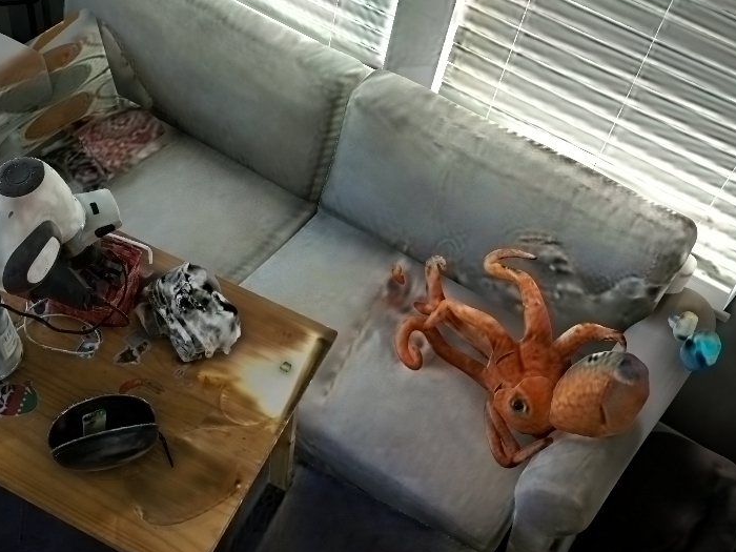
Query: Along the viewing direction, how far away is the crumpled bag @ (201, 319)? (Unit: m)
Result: 1.45
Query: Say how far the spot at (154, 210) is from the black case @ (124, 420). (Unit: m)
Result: 1.04
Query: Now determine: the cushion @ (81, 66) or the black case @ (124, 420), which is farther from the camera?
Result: cushion
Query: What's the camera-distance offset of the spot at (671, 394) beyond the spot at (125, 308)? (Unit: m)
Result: 0.62
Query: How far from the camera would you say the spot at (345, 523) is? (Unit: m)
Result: 1.91
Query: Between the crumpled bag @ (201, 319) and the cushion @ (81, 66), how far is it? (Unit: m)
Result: 1.25
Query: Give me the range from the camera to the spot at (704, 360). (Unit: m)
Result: 2.04
